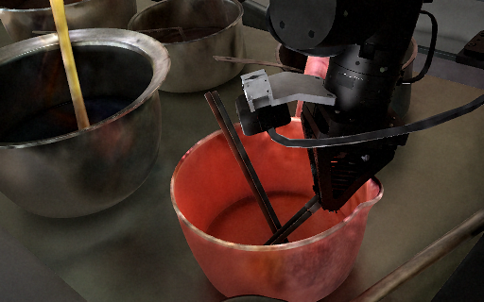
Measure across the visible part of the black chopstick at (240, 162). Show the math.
Real span ≈ 16.0 cm
Endpoints: (207, 93), (275, 232)
Span in the image = sqrt((275 - 207)^2 + (232 - 93)^2) = 155 px
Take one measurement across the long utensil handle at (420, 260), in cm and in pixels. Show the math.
Real span ≈ 1.7 cm
Endpoints: (416, 253), (427, 269)
Span in the image = sqrt((427 - 416)^2 + (269 - 253)^2) = 19 px
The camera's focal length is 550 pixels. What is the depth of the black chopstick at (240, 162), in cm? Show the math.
Depth = focal length * real span / span in the image = 550 * 16.0 / 155 = 56.8 cm
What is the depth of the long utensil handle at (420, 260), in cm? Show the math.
Depth = focal length * real span / span in the image = 550 * 1.7 / 19 = 49.2 cm
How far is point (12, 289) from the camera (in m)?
0.39
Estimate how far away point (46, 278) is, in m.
0.39
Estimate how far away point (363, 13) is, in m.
0.37
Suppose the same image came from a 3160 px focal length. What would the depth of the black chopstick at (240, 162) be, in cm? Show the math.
Depth = focal length * real span / span in the image = 3160 * 16.0 / 155 = 326.2 cm
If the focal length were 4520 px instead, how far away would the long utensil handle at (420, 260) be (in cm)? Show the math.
Depth = focal length * real span / span in the image = 4520 * 1.7 / 19 = 404.4 cm
